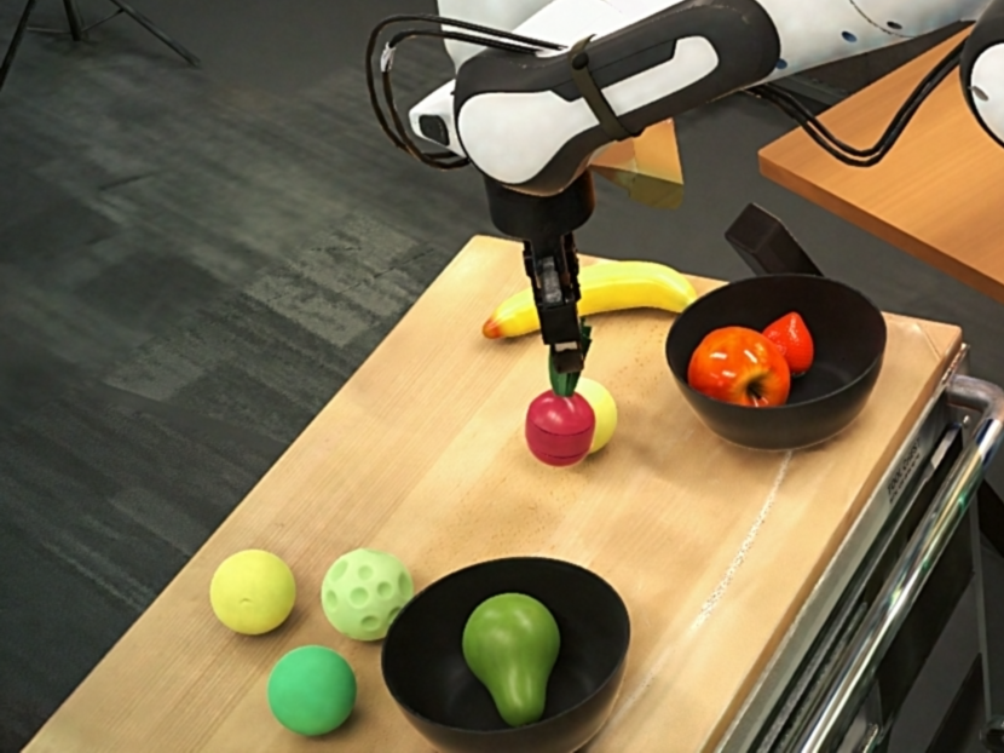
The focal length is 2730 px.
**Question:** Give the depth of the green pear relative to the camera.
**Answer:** The camera is 1.85 meters from the green pear.

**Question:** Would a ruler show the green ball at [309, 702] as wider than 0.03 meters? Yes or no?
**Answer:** Yes

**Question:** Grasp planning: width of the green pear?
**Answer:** Around 0.06 meters across.

